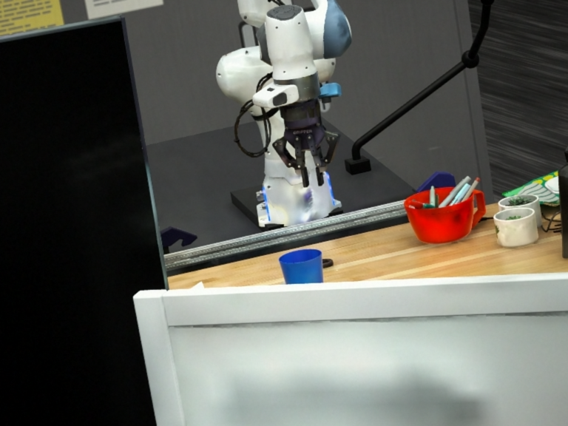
| point <254, 23> depth from viewpoint | 4.78 m |
| camera depth of point <5, 144> | 3.43 m |
| camera-to-point <322, 42> distance | 4.41 m |
| foreground pick, point <453, 274> vs point <346, 344> | point <346, 344> |
| point <425, 380> observed depth | 3.00 m |
| point <313, 166> depth (from camera) | 4.84 m |
